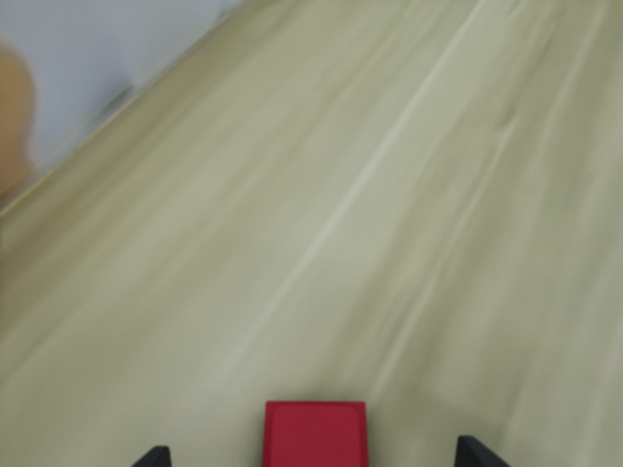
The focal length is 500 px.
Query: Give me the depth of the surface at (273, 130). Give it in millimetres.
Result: 243 mm
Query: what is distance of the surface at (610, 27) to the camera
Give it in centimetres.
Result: 29.4 cm
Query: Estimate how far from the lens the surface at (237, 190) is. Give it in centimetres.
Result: 22.2 cm
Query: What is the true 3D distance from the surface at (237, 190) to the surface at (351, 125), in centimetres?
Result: 6.6 cm
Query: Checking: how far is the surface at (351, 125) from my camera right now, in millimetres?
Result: 245 mm
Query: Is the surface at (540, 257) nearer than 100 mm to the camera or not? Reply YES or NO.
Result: NO
